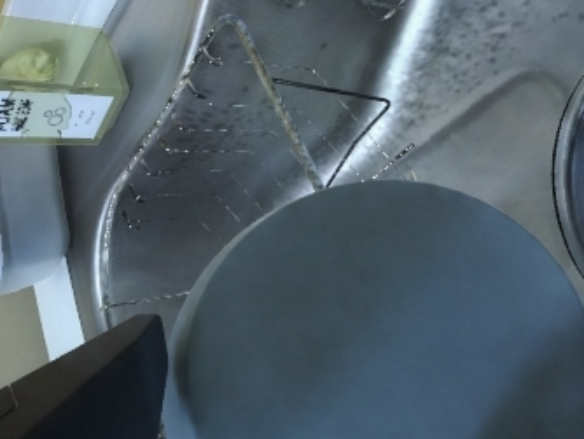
- How far is the blue handled disc at (392,369) from me, looking through this camera? Give it in centimetres. Use a full sentence.
- Measured from the camera, the blue handled disc at (392,369) is 10.1 cm away.
- How far is the soap dispenser bottle at (48,97) from me, looking through this camera? Give it in centimetres. Use a full sentence.
- Measured from the camera, the soap dispenser bottle at (48,97) is 39.1 cm away.
- How far is the wire sink rack at (266,79) from me, looking through this camera? Give it in centimetres. Use a full sentence.
- Measured from the camera, the wire sink rack at (266,79) is 31.1 cm away.
- How far is the spot at pixel (292,352) from me, looking through this camera? Give it in centimetres. Use a full sentence.
- Measured from the camera, the spot at pixel (292,352) is 10.3 cm away.
- How far is the spot at pixel (462,417) from me, looking through this camera? Give it in centimetres. Use a full sentence.
- Measured from the camera, the spot at pixel (462,417) is 9.6 cm away.
